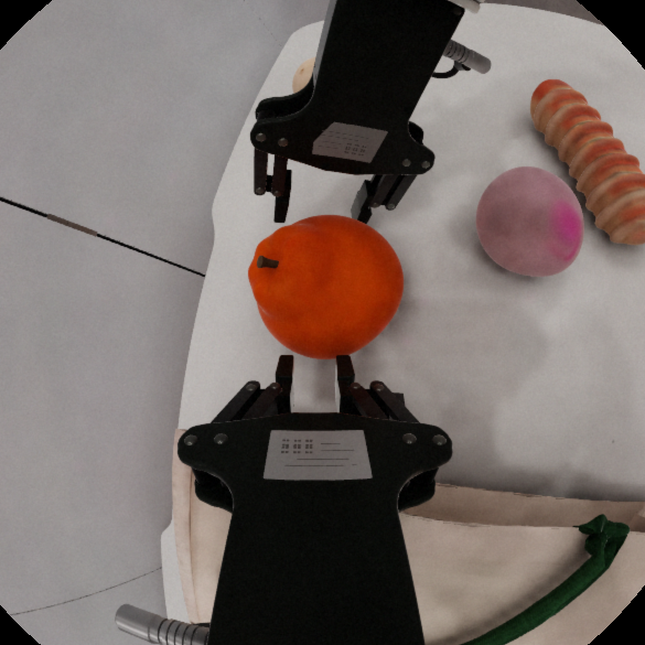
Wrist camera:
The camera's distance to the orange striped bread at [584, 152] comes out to 11.1 centimeters.
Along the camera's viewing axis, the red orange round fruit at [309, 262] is 12.5 centimeters out.
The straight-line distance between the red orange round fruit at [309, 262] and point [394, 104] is 7.9 centimeters.
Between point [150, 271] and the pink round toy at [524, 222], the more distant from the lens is point [150, 271].
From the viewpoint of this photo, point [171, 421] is 27.6 centimeters away.
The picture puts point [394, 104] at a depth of 9.2 centimeters.
